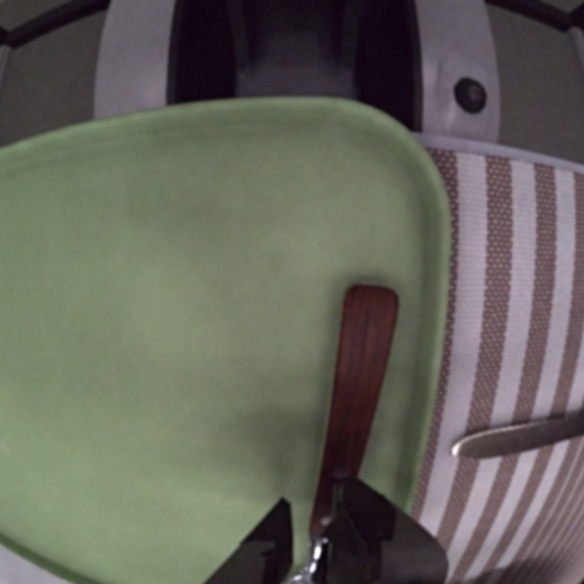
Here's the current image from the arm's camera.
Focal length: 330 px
What's the 3D distance the spot at (414, 334) to the spot at (130, 583)? Tell me briefly.
Looks like 226 millimeters.
distance from the table knife @ (510, 439) to the spot at (309, 458)? Tell me briefly.
82 millimeters
Say the depth of the table knife @ (510, 439). Tell me briefly.
Roughly 104 millimeters from the viewpoint.
Of the spot at (225, 186) and the spot at (308, 33), which has the smaller depth? Answer in a sentence.
The spot at (225, 186) is nearer the lens.
